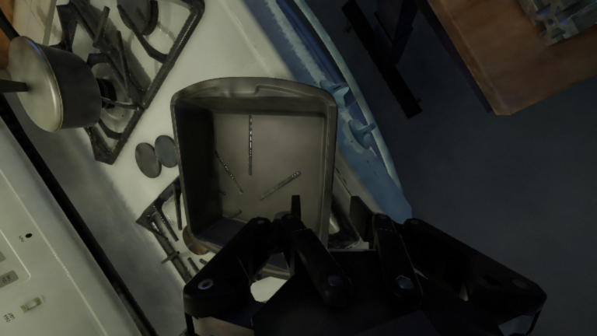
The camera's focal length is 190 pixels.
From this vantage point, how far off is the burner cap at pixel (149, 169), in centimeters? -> 40.6 cm
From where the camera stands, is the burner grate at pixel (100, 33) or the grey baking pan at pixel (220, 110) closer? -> The grey baking pan
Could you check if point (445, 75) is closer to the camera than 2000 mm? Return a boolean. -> True
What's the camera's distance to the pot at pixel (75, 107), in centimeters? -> 34.3 cm
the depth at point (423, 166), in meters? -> 1.007 m
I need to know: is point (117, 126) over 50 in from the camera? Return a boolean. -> False
